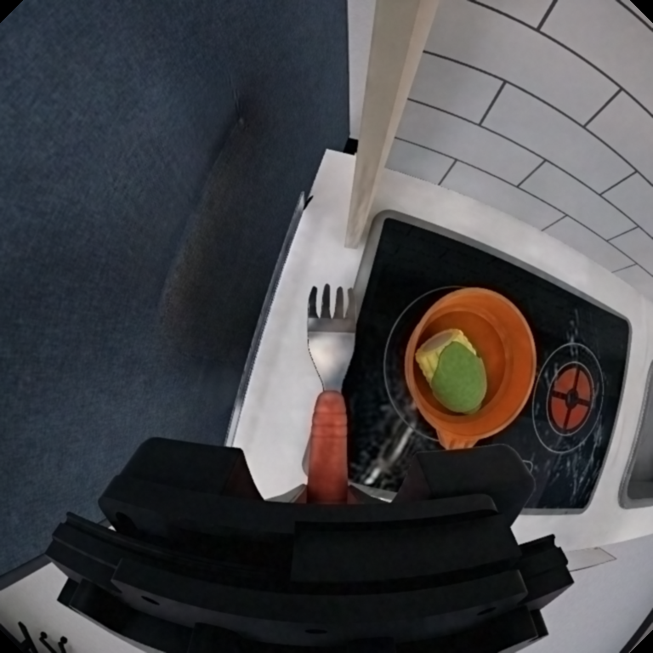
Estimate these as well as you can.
true distance the fork at (324,334) to the surface at (289,281): 0.06 meters
true distance the surface at (50,431) to the surface at (583,402): 0.43 meters
true distance the surface at (559,498) to the surface at (622,366): 0.13 meters
true distance the surface at (287,311) to the surface at (431,270): 0.10 meters
the fork at (324,334) camera depth: 0.15 meters
